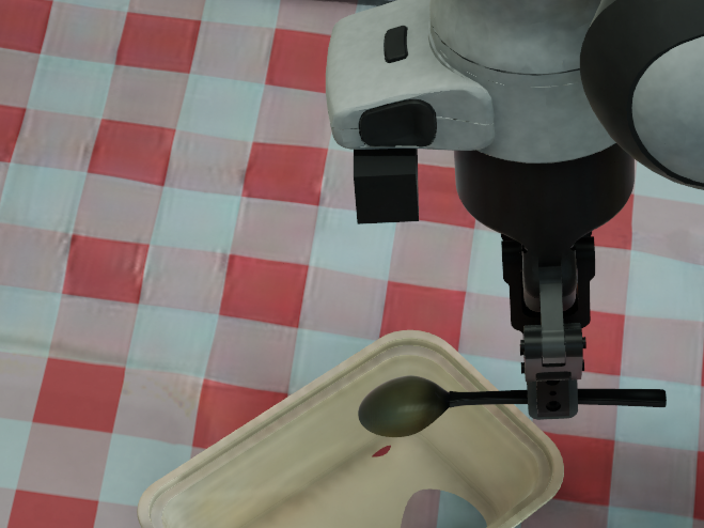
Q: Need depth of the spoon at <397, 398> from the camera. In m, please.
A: about 1.47 meters
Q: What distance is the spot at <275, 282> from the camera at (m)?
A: about 1.65 meters
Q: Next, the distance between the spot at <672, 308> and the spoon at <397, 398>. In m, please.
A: about 0.24 meters
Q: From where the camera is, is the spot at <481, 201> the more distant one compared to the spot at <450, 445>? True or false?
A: false
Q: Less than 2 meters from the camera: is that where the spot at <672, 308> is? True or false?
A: true
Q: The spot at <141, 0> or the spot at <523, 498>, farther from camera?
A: the spot at <141, 0>
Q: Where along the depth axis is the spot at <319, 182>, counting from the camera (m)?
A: about 1.69 meters
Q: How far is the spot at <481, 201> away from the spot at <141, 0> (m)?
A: about 0.45 meters
